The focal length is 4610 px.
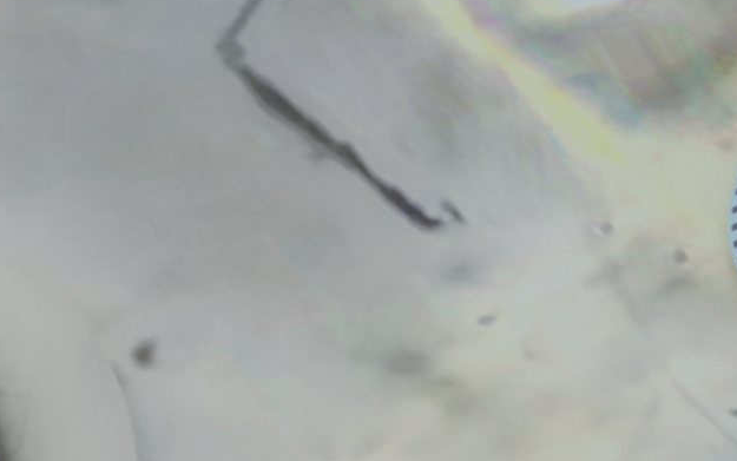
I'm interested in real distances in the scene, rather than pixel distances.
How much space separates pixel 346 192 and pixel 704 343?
0.14 metres

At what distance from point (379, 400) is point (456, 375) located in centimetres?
2.0

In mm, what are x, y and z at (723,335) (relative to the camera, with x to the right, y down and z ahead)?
(82, 24, 1064)

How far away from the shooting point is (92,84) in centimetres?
126.6

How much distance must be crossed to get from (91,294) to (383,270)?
0.294ft

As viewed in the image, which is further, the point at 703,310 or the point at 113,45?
the point at 113,45

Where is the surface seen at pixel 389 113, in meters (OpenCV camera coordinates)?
(0.005, -0.030, 1.192)

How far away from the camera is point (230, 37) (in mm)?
1253

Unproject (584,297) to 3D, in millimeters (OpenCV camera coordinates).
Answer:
(51, 16, 1098)

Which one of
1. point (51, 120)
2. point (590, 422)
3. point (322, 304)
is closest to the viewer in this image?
point (590, 422)

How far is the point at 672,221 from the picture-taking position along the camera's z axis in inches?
43.51

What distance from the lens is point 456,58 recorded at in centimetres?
119.8

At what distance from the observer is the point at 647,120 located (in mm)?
1140

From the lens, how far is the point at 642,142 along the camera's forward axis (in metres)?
1.14

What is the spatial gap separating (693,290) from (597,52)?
110 millimetres

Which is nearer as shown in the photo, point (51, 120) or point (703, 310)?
point (703, 310)

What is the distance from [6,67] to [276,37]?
0.09 m

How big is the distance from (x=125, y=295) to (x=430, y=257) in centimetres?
9.1

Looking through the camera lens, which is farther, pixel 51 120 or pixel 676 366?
pixel 51 120

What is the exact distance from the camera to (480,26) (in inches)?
47.40

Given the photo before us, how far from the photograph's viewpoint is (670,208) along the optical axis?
3.640 ft

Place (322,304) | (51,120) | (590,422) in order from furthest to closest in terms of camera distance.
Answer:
(51,120) > (322,304) > (590,422)

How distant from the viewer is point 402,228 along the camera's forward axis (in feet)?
3.78
